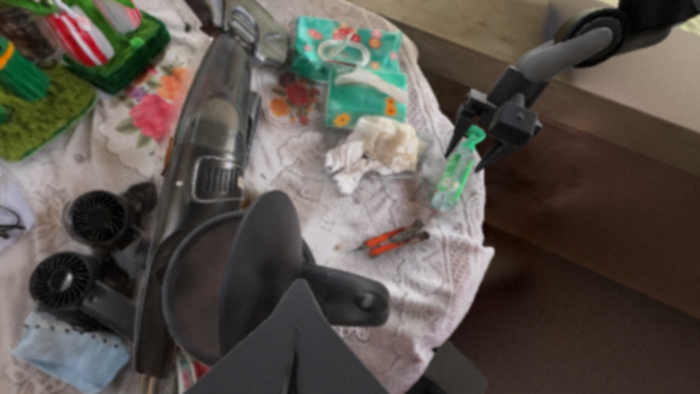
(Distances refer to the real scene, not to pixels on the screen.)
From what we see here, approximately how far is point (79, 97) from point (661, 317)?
7.137 feet

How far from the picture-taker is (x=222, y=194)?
35.1 centimetres

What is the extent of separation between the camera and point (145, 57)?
1.645ft

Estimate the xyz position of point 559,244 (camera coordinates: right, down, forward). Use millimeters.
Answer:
(869, 227, 1374)

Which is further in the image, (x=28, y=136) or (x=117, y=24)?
(x=117, y=24)

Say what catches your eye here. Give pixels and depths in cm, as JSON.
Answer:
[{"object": "blue folded cloth", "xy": [56, 342], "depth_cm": 30.0}, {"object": "green decoration", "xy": [12, 116], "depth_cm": 40.2}, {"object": "black handheld fan", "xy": [56, 279], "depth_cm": 30.9}, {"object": "crumpled white tissues", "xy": [400, 143], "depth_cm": 48.1}]

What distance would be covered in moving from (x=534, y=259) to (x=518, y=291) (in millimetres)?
179

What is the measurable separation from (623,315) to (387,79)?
5.204 ft

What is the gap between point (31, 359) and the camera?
284 millimetres

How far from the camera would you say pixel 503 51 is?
0.71 meters

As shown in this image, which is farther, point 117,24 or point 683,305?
point 683,305

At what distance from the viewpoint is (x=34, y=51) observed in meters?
0.45

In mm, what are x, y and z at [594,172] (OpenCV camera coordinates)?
(700, -57, 985)

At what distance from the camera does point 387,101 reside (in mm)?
496

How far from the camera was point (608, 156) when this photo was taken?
0.92 meters

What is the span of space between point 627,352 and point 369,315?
5.570 feet

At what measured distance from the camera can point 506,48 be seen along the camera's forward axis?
0.71 m

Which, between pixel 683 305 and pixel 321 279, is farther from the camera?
pixel 683 305
